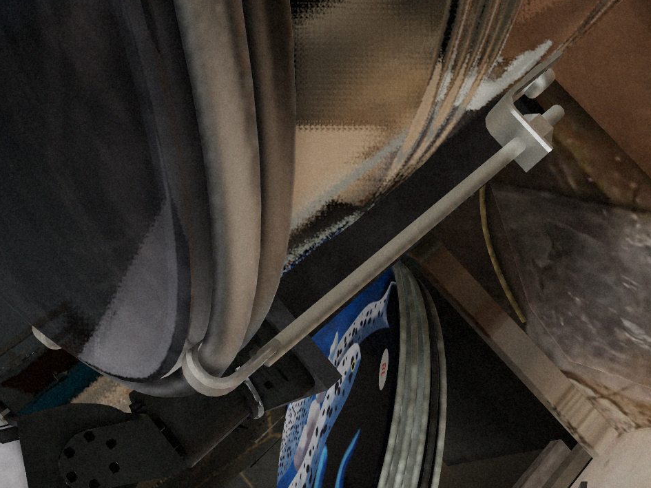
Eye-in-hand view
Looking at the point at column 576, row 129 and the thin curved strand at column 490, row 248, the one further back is the thin curved strand at column 490, row 248.
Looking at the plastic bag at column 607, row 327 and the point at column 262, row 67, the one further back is the plastic bag at column 607, row 327.
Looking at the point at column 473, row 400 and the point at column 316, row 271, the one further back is the point at column 473, row 400.
